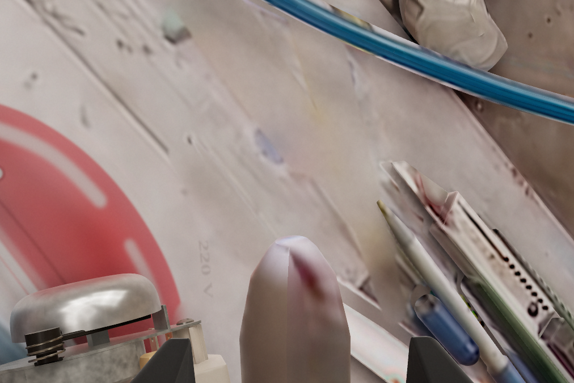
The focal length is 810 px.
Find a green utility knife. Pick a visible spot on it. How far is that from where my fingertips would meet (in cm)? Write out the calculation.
Where the fingertips would meet: at (300, 371), depth ≈ 11.1 cm
Green utility knife: at (501, 285), depth ≈ 32.8 cm
Ahead = object depth − fingertip depth = 32.8 − 11.1 = 21.7 cm
Right of the fingertips ≈ 8.6 cm
Down from the fingertips ≈ 1.0 cm
Straight-line distance = √(ahead² + right² + down²) = √(21.7² + 8.6² + 1.0²) = 23.4 cm
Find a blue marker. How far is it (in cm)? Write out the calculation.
Pixel: (456, 332)
Opposite edges: (419, 297), (476, 363)
Span in the image = √((476 − 419)² + (363 − 297)²) = 87 px
True span ≈ 3.4 cm
Distance = focal length × true span / span in the image = 810 × 3.4 / 87 = 31.7 cm
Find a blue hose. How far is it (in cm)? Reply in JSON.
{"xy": [442, 67], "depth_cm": 30.6}
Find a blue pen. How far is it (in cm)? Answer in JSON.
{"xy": [506, 382], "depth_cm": 33.0}
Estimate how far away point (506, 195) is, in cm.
35.2
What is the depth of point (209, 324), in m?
0.282
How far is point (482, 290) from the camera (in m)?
0.326
